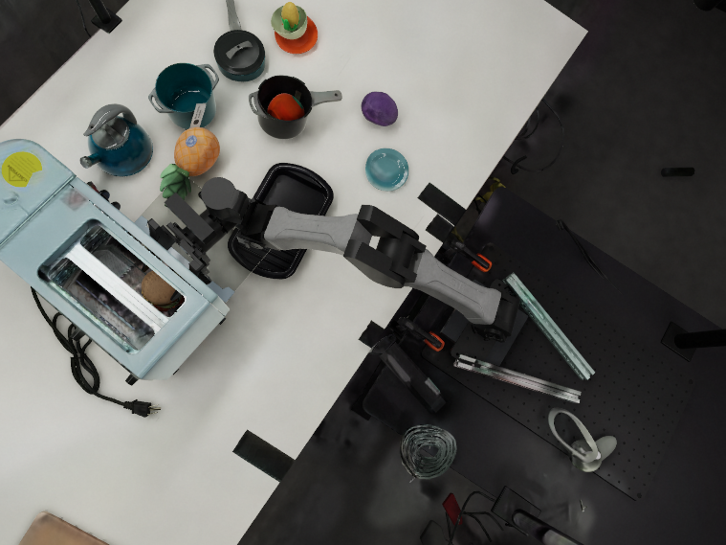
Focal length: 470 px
Distance of the surface at (490, 31) from the lens (millimeters)?
Estimated at 1221 mm.
Judging from the image, how far is the kettle near (119, 166) from the purple plush toy near (382, 108) (millimeters)?
That's roughly 571 mm.
Find how much deeper the purple plush toy near (382, 108) is than the light blue toaster oven near (51, 236) in this image. (in millimeters)
About 302 mm further away.
What distance separates the teal pot near (187, 93) from the camera (millimeters)?
Approximately 1065 mm.
How far from the small teal plate near (384, 176) is the teal pot near (187, 93) (millimeters)?
Roughly 480 mm in a straight line.
Report the depth value at the orange plush toy near (195, 152). (in millimeters)
961 mm, roughly.
Depth reading at the kettle near (119, 166) (millimeters)?
It's about 969 mm away.
Find the depth of the small teal plate near (384, 176). (in millimeters)
It's 1091 mm away.
